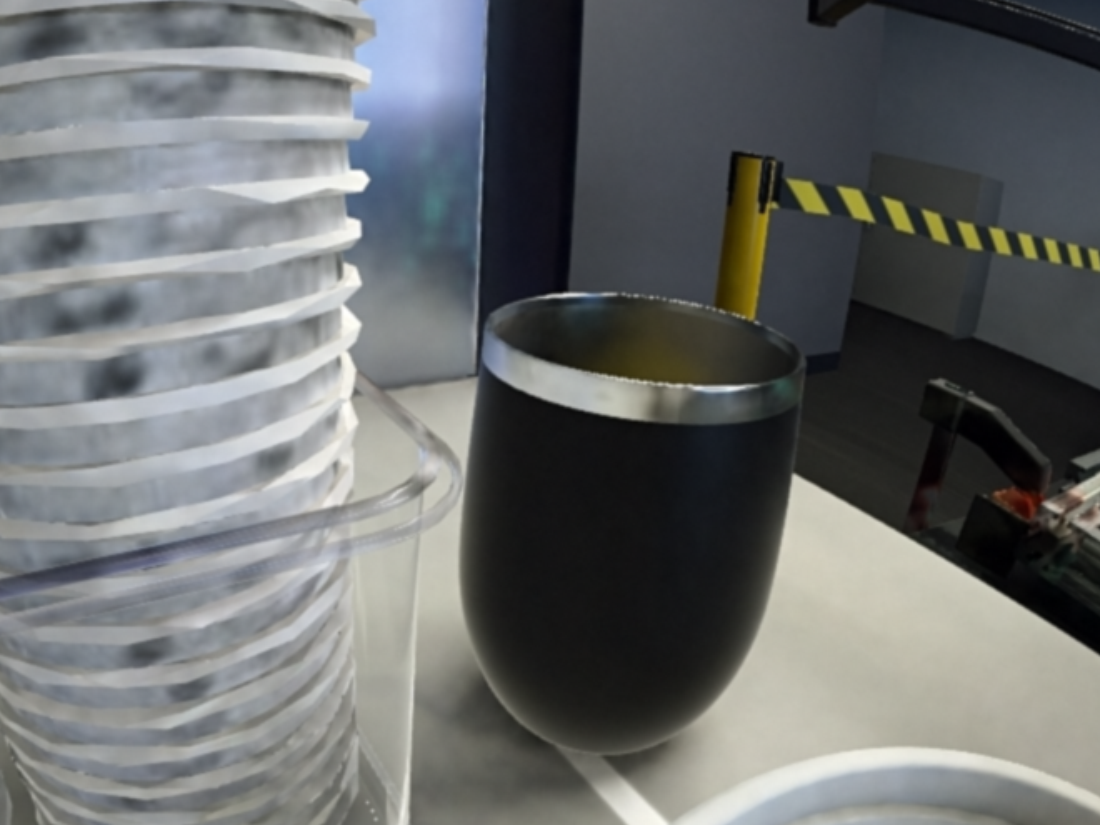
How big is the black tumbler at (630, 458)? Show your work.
True size ≈ 12.9 cm
Edge pixels: (591, 753), (652, 296)
Apparent size = sqrt((652 - 591)^2 + (753 - 296)^2) = 461 px
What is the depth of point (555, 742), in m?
0.201
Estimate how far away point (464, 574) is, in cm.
19.5
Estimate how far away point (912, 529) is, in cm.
45.7
